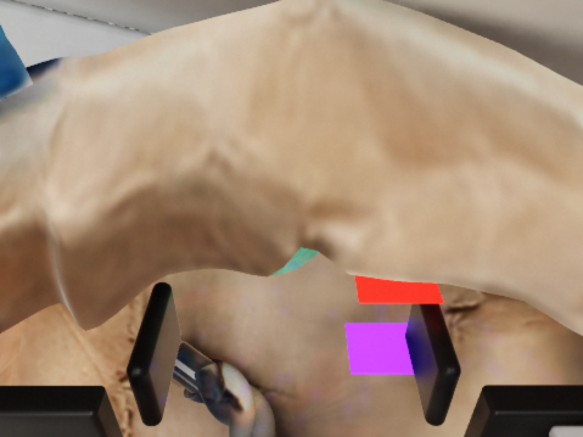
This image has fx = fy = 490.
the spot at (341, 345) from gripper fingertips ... 0.06 meters
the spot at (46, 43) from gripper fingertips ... 0.14 meters
